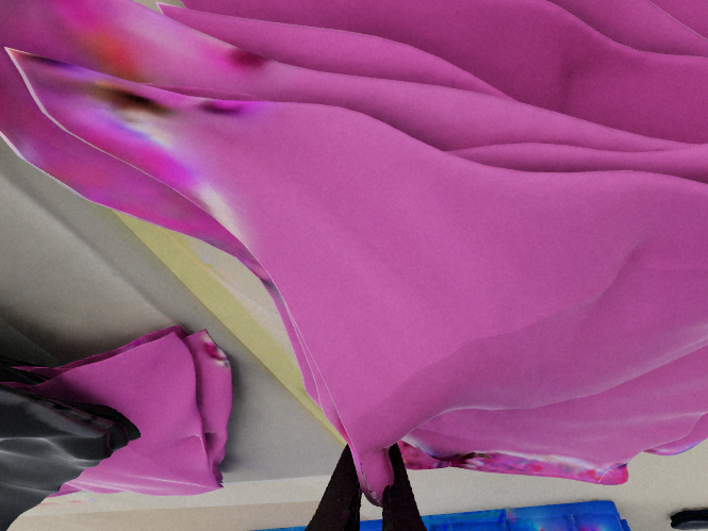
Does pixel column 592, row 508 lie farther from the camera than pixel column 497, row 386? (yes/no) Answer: yes
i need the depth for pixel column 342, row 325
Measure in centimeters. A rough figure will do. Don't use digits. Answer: seven centimetres
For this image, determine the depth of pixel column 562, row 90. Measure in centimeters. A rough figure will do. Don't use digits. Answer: eight centimetres
